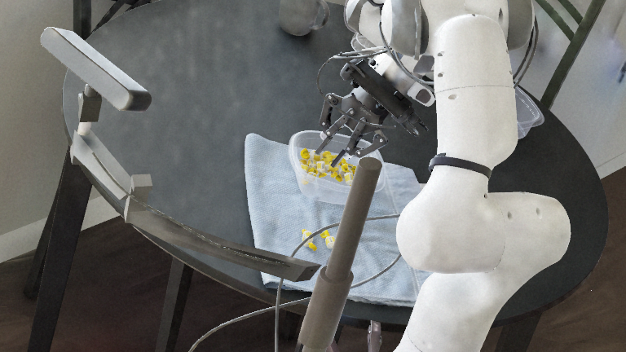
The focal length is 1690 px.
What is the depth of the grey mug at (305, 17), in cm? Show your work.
True size ≈ 10.9 cm
Edge pixels: (278, 17), (329, 17)
Size in the image = 329 - 278 = 51 px
Depth = focal length * true size / size in the image = 1690 * 10.9 / 51 = 361.2 cm
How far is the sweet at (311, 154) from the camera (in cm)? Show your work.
True size ≈ 6.0 cm
Edge pixels: (300, 153), (332, 157)
Size in the image = sqrt((332 - 300)^2 + (157 - 153)^2) = 32 px
Depth = focal length * true size / size in the image = 1690 * 6.0 / 32 = 316.9 cm
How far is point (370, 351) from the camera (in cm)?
262.5
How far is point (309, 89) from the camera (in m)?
3.319
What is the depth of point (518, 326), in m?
3.422
